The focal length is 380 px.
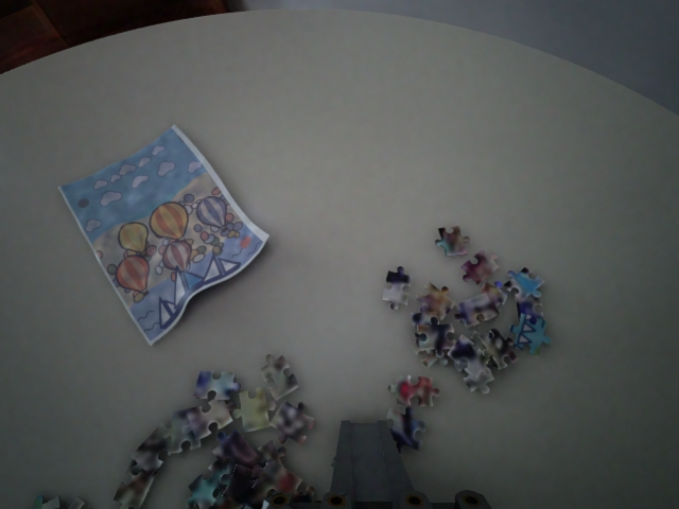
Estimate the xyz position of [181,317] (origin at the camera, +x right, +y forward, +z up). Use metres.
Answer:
(-0.094, 0.228, -0.038)

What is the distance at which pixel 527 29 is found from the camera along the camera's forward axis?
536 mm

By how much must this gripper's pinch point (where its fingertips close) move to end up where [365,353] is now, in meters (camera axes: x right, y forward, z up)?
(0.003, 0.028, 0.039)

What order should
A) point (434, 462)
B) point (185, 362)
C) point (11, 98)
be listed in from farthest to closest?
point (11, 98)
point (185, 362)
point (434, 462)

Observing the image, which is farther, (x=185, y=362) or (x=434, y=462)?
(x=185, y=362)

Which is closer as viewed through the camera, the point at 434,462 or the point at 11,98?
the point at 434,462

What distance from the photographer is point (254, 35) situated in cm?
33.0

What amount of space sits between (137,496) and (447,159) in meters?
0.273

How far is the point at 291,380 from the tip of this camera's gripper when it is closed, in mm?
51

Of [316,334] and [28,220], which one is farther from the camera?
[28,220]

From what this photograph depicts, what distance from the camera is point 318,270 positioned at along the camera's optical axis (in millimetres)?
240

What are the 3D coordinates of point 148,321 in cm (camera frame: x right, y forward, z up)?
(-11.3, 22.5, -4.0)

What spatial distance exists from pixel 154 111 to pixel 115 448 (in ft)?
0.768

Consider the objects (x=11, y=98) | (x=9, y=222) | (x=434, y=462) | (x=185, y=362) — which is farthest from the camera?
(x=11, y=98)

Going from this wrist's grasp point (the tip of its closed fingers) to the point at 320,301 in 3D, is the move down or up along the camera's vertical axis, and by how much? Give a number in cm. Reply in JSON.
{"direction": "up", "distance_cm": 6.7}

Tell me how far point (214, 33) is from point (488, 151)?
0.253m

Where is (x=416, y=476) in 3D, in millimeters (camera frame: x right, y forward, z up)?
(39, 193, -113)

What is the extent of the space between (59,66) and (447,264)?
35.0 cm

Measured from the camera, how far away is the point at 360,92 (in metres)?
0.302

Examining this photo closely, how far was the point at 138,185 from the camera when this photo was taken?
10.37 inches

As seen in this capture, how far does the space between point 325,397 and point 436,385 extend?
6.2 centimetres

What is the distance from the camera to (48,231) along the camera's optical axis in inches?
9.93

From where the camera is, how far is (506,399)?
0.683 ft

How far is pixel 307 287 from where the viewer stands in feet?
0.772

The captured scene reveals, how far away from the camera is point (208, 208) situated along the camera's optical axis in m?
0.255

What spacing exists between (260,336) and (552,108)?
274 millimetres

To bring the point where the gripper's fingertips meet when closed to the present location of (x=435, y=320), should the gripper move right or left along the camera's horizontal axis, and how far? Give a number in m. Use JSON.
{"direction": "right", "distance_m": 0.043}
